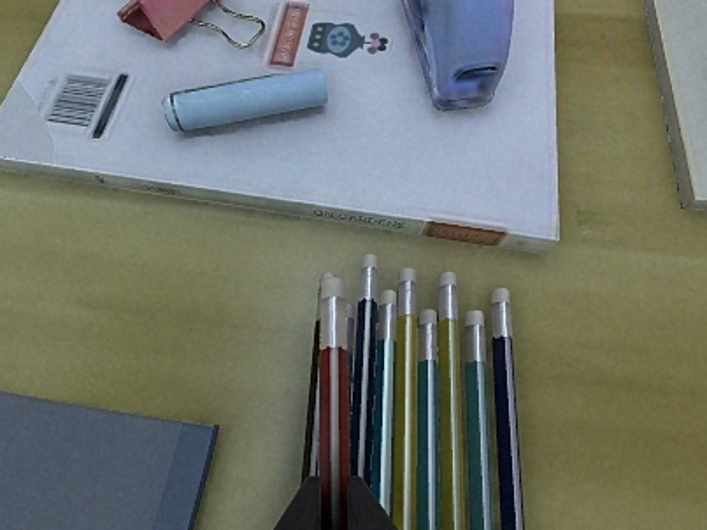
So how far away from us is the dark blue striped pencil at (x=499, y=315) in this picture (mm)? Answer in a sentence.
That's 149 millimetres.
Please report the distance between the lens and the yellow striped pencil at (x=446, y=393). In mm, please. Answer in a sentence.
The yellow striped pencil at (x=446, y=393) sits about 136 millimetres away.
What's the spatial distance between the pink binder clip at (x=151, y=18) and the teal striped pencil at (x=385, y=393) (mm)? Tell me briefly.
Roughly 185 millimetres.
Is the pink binder clip at (x=151, y=18) nearer to the point the photo was taken from than the teal striped pencil at (x=385, y=393)? Return a boolean.
False
